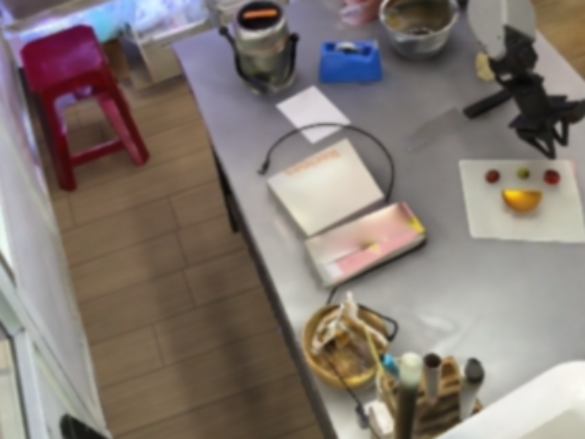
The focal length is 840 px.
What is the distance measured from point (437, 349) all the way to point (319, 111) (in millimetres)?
632

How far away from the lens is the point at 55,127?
2.724 m

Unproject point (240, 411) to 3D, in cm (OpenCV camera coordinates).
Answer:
(-15.2, 52.9, 242.0)

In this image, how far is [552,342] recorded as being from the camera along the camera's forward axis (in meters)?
1.597

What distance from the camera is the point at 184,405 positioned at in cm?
244.1

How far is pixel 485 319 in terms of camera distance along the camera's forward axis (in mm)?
1632

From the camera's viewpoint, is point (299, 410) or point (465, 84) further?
point (299, 410)

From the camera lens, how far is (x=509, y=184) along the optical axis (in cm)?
180.3

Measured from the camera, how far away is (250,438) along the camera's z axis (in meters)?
2.374

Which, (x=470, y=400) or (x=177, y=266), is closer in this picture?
(x=470, y=400)

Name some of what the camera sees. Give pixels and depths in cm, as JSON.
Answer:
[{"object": "white paper", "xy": [294, 111], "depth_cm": 197.8}, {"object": "metal container", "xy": [418, 28], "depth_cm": 210.2}, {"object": "white rectangular box", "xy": [319, 203], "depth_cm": 176.6}, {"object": "metal canister", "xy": [256, 58], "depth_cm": 192.1}, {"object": "red stool", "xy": [50, 61], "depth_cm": 267.7}]

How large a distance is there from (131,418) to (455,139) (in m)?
1.219

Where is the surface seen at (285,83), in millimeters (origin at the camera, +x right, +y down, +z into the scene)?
(-18, -320, 1976)

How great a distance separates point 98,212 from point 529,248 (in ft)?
5.297

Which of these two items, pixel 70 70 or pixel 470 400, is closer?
pixel 470 400

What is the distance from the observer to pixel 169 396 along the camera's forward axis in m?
2.458

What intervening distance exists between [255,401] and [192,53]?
0.989m

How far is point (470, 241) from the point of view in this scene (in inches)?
68.20
